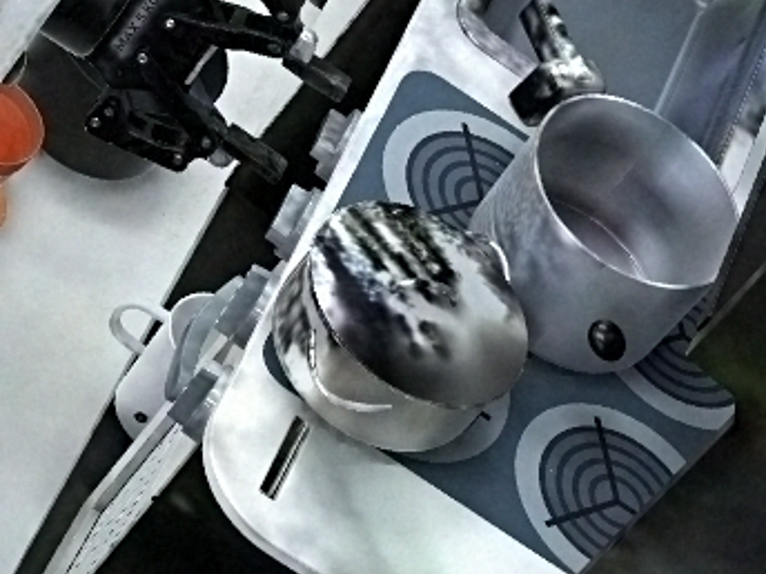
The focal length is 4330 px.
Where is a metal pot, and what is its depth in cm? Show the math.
Position in the image: (377, 303)
Edge pixels: (330, 215), (506, 391)
Span in the image = √((506 - 330)² + (391 - 215)²) = 249 px
Physical span ≈ 12.1 cm
Depth = focal length × physical span / span in the image = 4330 × 12.1 / 249 = 210.4 cm
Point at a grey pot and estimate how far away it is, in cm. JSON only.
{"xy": [615, 185], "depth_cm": 226.8}
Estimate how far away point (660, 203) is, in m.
2.261
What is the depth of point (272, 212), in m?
2.810
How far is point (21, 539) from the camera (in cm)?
264.9
